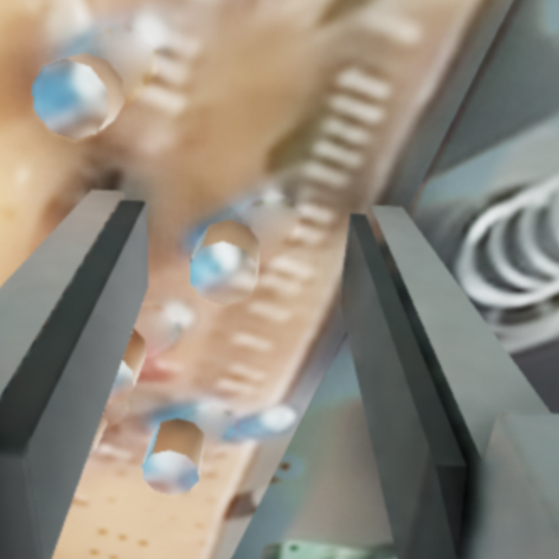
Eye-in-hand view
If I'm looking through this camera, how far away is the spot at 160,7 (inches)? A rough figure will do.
About 3 inches

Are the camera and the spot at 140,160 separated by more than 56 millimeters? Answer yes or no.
Yes

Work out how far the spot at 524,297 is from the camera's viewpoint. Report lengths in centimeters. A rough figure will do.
About 10 centimeters

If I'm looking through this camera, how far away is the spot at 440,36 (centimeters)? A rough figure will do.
About 8 centimeters

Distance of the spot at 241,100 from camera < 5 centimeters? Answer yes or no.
No

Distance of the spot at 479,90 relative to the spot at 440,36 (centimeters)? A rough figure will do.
About 1 centimeter

